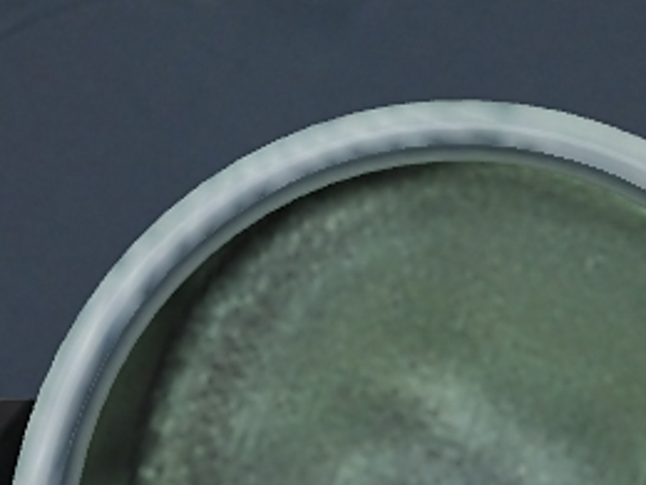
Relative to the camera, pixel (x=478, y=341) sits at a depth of 10.0 cm.
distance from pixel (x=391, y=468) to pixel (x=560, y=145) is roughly 2.4 cm
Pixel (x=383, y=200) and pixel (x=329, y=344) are 1.0 cm apart.
